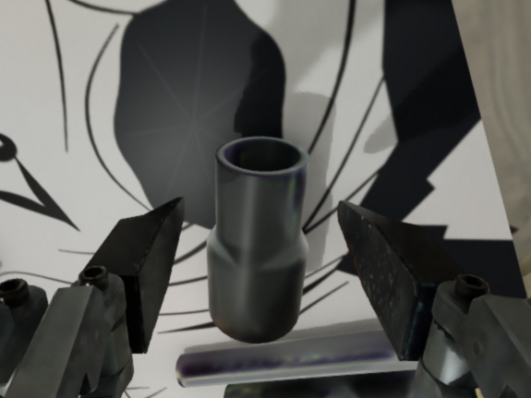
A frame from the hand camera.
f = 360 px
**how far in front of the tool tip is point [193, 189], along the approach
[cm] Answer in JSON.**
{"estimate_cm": 3.8}

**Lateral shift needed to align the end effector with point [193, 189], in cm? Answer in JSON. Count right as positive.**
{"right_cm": -3.0}

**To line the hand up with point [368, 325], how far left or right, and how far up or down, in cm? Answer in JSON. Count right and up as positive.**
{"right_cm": 6.2, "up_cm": -8.5}

